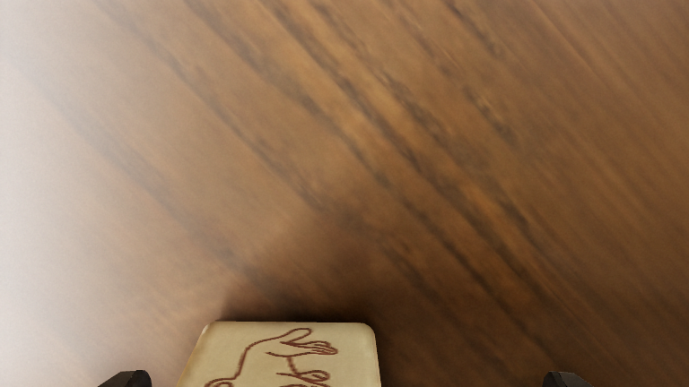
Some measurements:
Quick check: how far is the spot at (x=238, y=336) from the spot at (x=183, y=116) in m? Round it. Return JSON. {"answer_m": 0.04}
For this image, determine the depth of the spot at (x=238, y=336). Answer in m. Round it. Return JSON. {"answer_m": 0.10}
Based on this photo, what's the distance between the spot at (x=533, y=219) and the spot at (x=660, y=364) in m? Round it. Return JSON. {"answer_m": 0.04}
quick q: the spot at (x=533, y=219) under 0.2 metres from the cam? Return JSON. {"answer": true}
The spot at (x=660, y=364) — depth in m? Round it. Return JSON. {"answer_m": 0.11}
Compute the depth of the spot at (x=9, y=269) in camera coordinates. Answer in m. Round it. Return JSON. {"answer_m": 0.11}
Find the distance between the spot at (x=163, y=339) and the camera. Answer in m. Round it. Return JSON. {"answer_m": 0.11}
